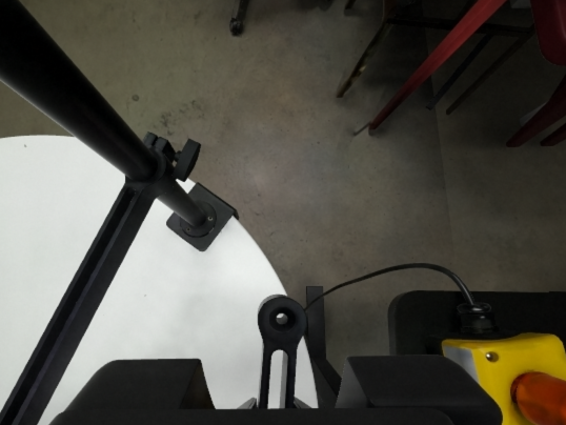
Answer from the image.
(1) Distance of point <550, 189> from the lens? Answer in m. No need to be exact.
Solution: approximately 1.3 m
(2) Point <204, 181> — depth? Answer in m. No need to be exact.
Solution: approximately 1.1 m
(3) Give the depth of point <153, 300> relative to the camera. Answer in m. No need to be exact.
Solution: approximately 0.3 m
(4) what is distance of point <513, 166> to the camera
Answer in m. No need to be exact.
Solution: approximately 1.3 m
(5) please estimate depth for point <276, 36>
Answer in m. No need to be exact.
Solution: approximately 1.4 m
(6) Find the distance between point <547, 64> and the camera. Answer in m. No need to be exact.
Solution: approximately 1.4 m
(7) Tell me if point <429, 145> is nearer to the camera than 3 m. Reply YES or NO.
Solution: YES
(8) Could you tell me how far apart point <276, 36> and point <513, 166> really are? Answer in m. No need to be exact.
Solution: approximately 1.3 m
